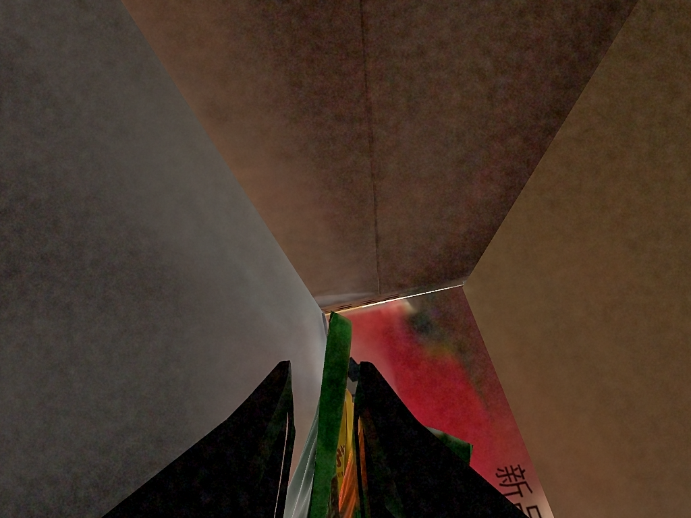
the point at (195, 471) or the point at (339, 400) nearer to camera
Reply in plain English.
The point at (195, 471), by the look of it.
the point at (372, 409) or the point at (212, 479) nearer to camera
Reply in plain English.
The point at (212, 479), by the look of it.
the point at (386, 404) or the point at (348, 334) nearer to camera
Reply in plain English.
The point at (386, 404), by the look of it.
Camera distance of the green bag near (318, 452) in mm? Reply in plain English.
75 mm.
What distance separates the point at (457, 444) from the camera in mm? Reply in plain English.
I'd estimate 85 mm.
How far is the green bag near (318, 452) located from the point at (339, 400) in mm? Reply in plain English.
Approximately 16 mm.
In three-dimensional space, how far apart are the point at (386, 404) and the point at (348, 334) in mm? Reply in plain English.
Straight line: 26 mm.
